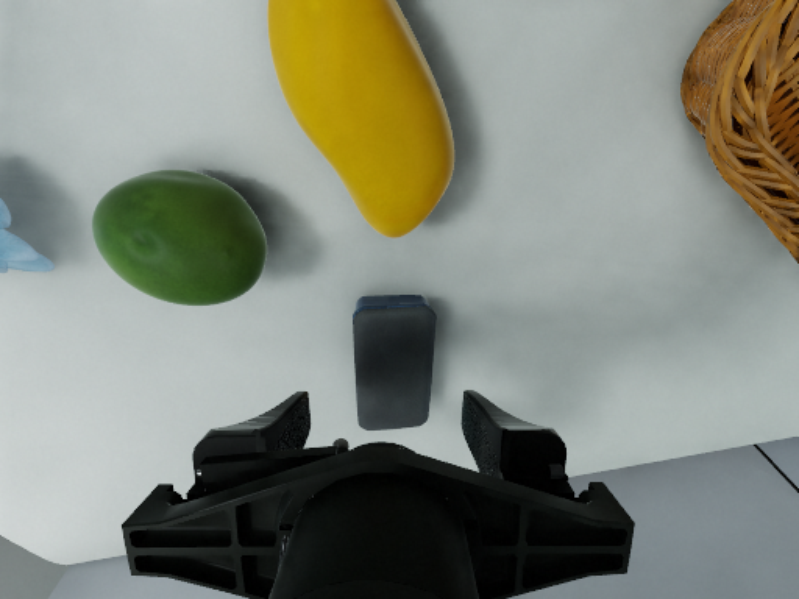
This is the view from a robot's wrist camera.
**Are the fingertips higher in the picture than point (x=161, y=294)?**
no

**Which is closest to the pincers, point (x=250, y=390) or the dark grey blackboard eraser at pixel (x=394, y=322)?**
the dark grey blackboard eraser

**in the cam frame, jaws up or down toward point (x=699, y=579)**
down

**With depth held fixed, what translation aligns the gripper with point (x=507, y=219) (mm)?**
73 mm to the right, 107 mm up

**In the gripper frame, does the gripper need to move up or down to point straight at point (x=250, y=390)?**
down

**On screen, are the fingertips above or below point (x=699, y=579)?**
above

